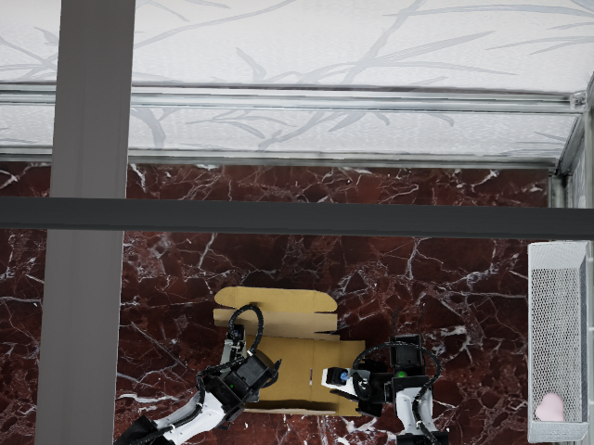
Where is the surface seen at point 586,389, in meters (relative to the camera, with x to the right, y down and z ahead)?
(0.522, 0.303, 4.270)

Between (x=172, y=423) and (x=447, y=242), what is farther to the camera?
(x=447, y=242)

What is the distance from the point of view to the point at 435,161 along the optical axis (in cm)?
471.2

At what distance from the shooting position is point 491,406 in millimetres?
4555

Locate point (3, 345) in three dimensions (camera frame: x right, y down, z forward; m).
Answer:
(-0.570, 0.239, 4.586)

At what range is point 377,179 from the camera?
15.321 ft

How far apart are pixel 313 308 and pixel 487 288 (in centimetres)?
41.0

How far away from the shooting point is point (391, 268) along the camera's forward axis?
4624mm

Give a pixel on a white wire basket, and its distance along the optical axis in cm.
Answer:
[572, 248], 429.0 cm

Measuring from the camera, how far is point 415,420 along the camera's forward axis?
4.16 m

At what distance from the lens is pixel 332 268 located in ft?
15.17

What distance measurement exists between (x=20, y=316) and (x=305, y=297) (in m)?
0.60

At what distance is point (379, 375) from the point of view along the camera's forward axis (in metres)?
4.42

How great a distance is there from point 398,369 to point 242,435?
37.5cm

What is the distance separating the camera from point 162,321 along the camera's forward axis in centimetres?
459.8

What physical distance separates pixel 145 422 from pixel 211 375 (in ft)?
0.83
